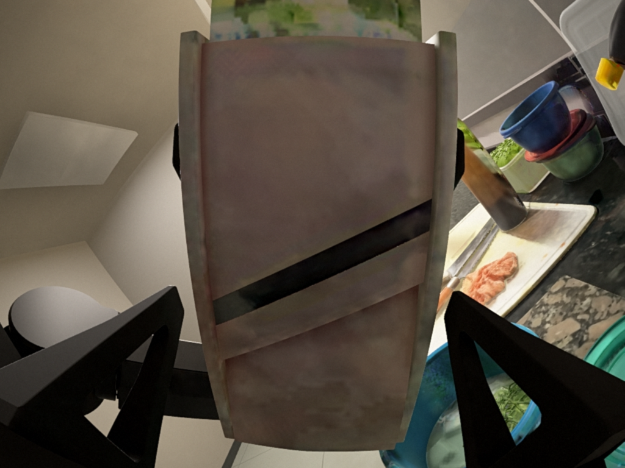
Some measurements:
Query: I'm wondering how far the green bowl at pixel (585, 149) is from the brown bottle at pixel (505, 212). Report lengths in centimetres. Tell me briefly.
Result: Best guess: 22.2 cm.
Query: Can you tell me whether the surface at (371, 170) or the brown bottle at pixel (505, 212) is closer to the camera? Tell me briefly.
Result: That would be the surface at (371, 170).
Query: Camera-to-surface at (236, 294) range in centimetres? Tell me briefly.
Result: The surface at (236, 294) sits about 11.0 cm away.
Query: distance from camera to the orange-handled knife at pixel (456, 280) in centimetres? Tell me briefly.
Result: Somewhere near 60.7 cm.
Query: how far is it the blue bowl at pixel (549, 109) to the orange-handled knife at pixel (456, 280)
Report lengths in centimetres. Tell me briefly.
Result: About 38.8 cm apart.
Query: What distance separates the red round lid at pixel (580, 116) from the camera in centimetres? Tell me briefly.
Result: Its depth is about 45.4 cm.
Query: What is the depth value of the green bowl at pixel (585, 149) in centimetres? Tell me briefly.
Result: About 45.0 cm from the camera.
